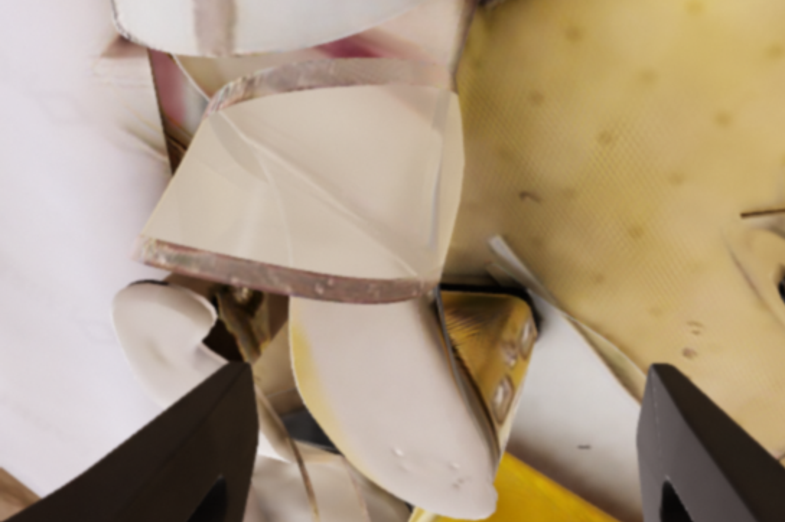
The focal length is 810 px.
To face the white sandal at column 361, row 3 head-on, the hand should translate 2.1 cm left and 3.0 cm up.
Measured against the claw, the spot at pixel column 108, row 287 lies left.
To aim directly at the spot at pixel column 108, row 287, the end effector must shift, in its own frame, down.
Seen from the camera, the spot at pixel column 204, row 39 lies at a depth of 17.8 cm.
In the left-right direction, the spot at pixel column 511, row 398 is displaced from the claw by 1.5 cm right.
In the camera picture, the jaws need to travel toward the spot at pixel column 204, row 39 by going up.
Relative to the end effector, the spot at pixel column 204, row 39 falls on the left.
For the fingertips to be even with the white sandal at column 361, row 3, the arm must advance 8.2 cm.
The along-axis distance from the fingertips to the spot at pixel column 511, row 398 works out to 12.7 cm.
